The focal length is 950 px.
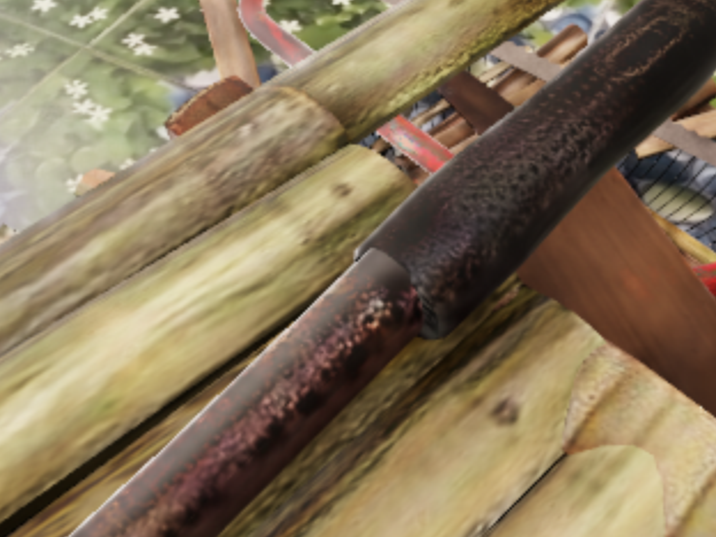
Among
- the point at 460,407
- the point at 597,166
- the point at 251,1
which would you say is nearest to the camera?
the point at 460,407

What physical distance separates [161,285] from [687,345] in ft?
0.387

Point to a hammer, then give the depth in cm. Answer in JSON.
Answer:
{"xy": [414, 267], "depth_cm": 16.9}

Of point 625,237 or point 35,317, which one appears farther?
point 625,237

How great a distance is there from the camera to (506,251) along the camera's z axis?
178 mm

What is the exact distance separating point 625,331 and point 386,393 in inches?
2.72

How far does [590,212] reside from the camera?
0.790 ft

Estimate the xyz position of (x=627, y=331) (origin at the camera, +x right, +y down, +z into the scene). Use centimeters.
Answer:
(6.3, 1.5, 21.7)

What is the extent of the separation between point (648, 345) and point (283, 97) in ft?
0.343

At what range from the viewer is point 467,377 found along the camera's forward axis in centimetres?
17.8

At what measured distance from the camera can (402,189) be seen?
0.210m

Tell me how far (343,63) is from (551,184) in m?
0.089

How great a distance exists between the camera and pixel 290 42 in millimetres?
770

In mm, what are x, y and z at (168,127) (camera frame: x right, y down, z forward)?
(-49, -37, 249)

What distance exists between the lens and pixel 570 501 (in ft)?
0.534

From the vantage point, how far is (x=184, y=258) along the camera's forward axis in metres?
0.197

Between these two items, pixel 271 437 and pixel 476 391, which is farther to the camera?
pixel 476 391

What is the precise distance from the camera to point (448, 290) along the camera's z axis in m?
0.169
